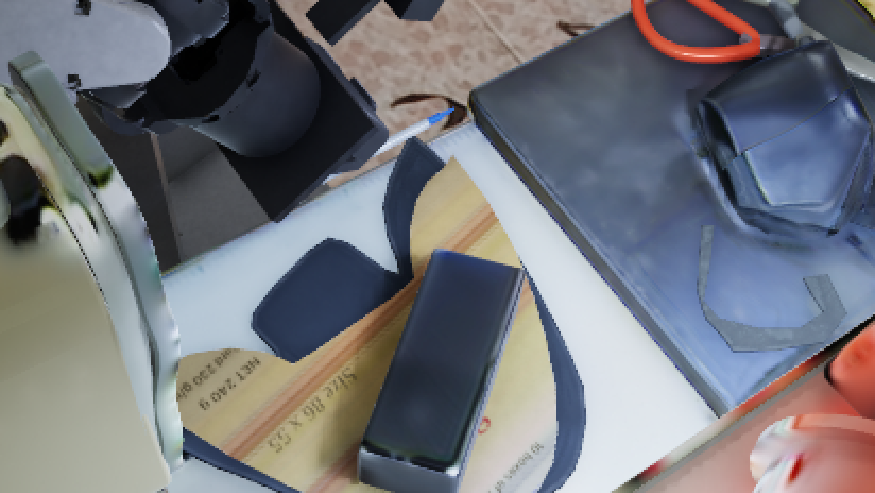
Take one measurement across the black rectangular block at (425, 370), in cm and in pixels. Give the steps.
True span ≈ 5.4 cm
Edges: (390, 359), (490, 391)
Apparent span = √((490 − 390)² + (391 − 359)²) = 105 px
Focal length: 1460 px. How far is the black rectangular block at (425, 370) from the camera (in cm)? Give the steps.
Distance = focal length × true span ÷ apparent span = 1460 × 5.4 ÷ 105 = 75.1 cm
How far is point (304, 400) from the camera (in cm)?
79.3
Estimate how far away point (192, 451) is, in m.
0.774
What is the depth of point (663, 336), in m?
0.816
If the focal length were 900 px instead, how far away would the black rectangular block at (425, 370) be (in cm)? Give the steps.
Distance = focal length × true span ÷ apparent span = 900 × 5.4 ÷ 105 = 46.3 cm
